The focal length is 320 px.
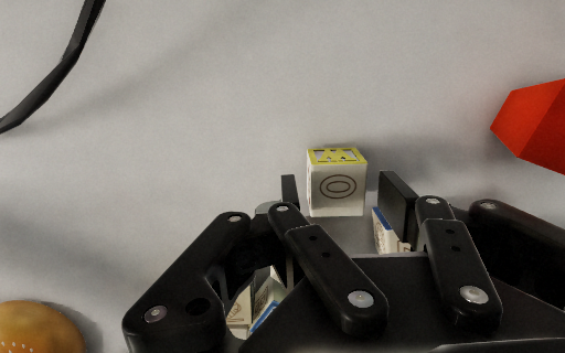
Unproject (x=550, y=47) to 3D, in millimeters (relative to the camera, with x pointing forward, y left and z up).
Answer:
(172, -145, 70)

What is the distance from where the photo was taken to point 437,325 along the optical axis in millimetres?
71

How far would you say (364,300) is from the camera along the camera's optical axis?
0.231 feet

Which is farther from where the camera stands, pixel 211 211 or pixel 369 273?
pixel 211 211

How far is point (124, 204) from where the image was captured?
20.3cm

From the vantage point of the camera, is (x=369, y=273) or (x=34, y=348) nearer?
(x=369, y=273)

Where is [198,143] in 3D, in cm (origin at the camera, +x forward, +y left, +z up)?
(19.0, 5.1, 2.0)

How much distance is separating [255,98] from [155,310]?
0.13 m

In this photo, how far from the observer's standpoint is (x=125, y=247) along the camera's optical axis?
0.21m

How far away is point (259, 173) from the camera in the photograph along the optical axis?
0.20 metres

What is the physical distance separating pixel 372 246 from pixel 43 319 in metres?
0.24

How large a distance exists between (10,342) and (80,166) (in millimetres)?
139

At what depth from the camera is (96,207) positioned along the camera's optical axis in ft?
0.67

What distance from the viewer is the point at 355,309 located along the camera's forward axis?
6.8 centimetres

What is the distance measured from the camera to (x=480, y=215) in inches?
4.54

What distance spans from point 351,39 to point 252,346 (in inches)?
6.15

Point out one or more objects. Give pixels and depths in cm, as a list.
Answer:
- cube (345, 183): 16.6 cm

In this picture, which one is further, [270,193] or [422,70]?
[270,193]
